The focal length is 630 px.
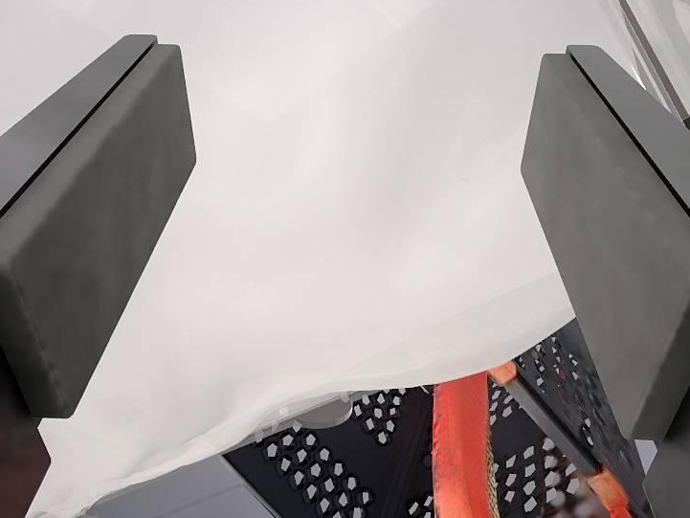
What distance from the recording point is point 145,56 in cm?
7.8

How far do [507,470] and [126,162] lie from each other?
33.19 inches

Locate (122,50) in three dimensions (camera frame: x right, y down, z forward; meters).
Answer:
(-0.028, -0.026, 0.078)

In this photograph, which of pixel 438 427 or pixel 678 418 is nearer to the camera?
pixel 678 418

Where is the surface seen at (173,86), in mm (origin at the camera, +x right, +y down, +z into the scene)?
(-22, -22, 80)

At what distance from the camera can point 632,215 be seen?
52 millimetres

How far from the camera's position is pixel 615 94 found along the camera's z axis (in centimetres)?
6.8

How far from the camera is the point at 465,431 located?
34.9 centimetres

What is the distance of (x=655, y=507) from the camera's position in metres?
0.053

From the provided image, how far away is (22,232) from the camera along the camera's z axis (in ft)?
0.152

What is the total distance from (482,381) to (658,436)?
0.390 metres

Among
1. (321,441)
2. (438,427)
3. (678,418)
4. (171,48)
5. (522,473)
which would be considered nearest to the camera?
(678,418)

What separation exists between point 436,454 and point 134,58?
0.296 metres

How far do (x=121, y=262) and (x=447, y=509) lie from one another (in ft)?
0.877

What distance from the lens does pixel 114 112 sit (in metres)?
0.064

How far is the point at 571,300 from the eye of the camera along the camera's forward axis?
0.067m

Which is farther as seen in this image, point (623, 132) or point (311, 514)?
point (311, 514)

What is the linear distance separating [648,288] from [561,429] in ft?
1.602

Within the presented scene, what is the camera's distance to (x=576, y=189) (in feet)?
0.218

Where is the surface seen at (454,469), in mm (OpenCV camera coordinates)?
(54, 105, 312)

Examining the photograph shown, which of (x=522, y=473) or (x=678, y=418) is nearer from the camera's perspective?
(x=678, y=418)

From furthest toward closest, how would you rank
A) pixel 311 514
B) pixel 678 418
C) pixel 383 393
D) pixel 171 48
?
pixel 383 393
pixel 311 514
pixel 171 48
pixel 678 418

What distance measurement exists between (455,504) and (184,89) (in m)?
0.260
